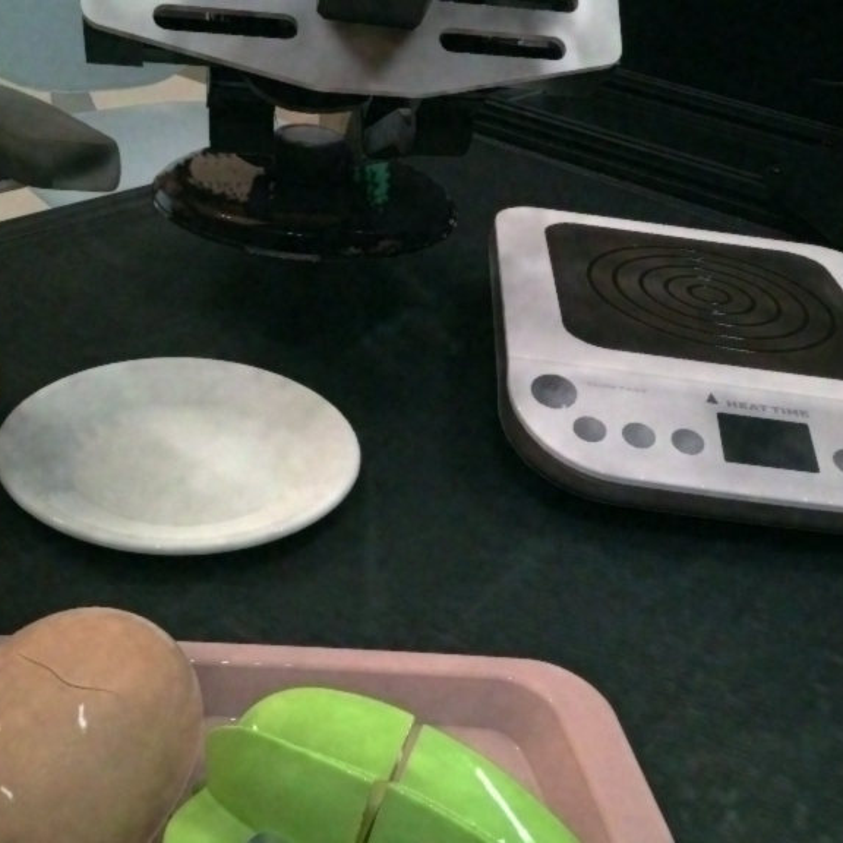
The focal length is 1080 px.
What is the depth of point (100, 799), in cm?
16.7
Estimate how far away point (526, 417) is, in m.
0.308
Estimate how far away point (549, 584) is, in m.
0.286
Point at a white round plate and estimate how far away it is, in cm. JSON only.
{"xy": [173, 451], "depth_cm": 31.0}
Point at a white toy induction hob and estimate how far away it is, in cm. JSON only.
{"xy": [716, 417], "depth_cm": 31.7}
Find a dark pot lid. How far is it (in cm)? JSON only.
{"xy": [270, 220], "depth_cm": 36.0}
